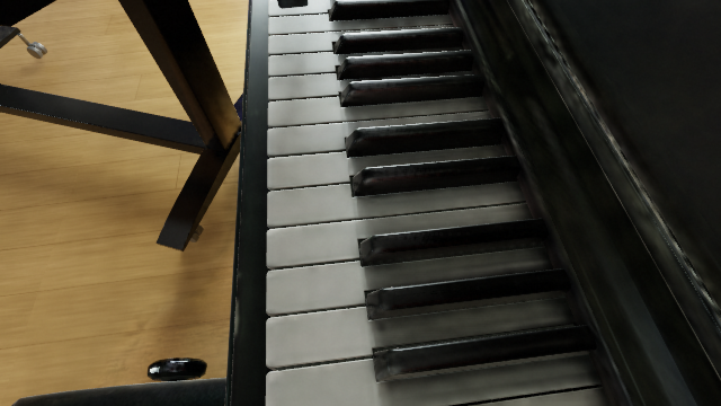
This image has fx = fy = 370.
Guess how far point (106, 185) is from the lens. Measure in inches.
44.9 inches.
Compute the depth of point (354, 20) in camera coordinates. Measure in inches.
11.5 inches.
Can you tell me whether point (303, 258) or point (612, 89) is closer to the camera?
Pretty sure it's point (612, 89).
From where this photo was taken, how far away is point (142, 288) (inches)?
That's 38.1 inches.
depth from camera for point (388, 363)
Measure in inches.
Looks like 6.0 inches.
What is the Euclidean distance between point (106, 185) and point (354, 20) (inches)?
My estimate is 45.7 inches.
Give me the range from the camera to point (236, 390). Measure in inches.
Approximately 6.8 inches.
